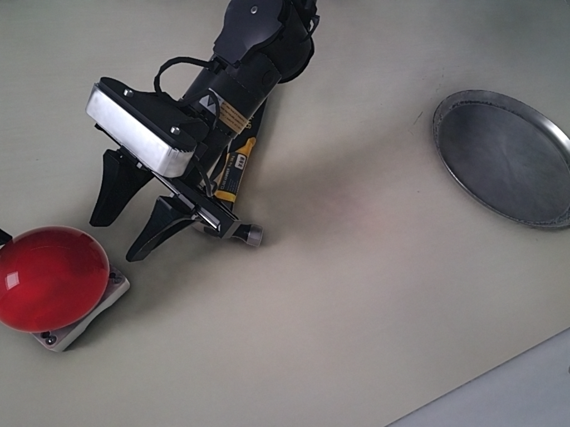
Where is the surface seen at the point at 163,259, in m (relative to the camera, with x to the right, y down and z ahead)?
(-0.128, 0.049, 0.368)

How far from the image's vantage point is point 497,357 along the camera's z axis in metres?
0.386

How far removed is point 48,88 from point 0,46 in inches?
3.89

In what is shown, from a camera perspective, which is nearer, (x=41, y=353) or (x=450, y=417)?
(x=450, y=417)

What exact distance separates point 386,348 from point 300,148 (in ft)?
0.885

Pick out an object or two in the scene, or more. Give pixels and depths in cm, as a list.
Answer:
- silver metal plate (517, 184): 52.0 cm
- red button (64, 273): 27.4 cm

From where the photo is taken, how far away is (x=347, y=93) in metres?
0.549

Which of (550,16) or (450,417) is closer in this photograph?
(450,417)

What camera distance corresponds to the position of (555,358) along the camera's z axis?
318 mm

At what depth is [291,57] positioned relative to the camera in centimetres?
29.7

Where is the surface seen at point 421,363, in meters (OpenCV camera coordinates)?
(0.143, 0.158, 0.367)

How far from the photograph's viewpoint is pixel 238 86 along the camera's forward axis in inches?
11.19

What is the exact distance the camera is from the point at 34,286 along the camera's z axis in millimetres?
264

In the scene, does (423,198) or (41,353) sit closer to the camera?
(41,353)

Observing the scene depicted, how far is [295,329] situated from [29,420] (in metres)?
0.236

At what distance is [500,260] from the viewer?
1.477ft

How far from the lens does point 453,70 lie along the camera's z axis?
0.634m

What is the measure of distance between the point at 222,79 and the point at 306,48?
0.082 m
